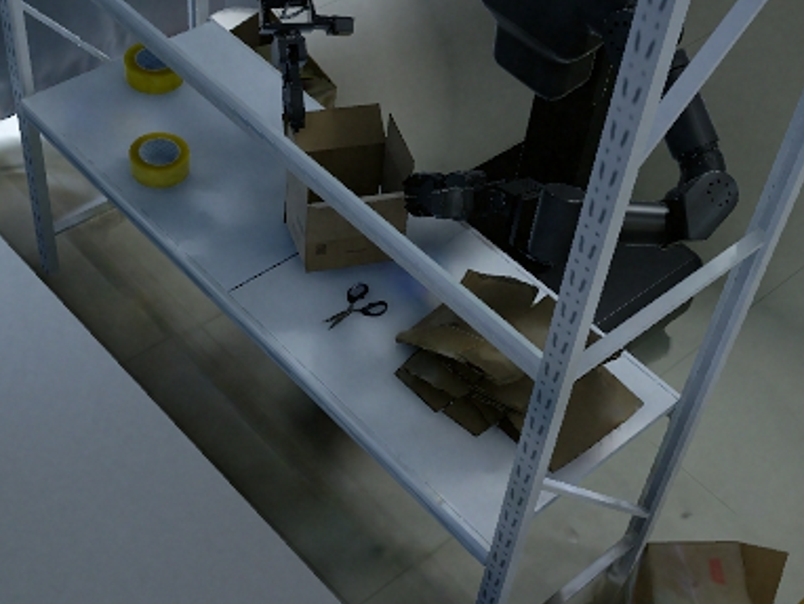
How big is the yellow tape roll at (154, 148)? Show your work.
True span: about 11.8 cm
Edge pixels: (128, 160), (189, 160)
Span in the image = 189 - 128 = 61 px
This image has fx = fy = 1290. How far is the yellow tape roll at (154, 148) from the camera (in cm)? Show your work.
Depth = focal length * true span / span in the image = 1290 * 11.8 / 61 = 249.5 cm
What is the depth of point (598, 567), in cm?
253.9
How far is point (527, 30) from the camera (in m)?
2.317
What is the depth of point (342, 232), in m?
2.368
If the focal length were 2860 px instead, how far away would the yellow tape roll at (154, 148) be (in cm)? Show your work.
Depth = focal length * true span / span in the image = 2860 * 11.8 / 61 = 553.2 cm
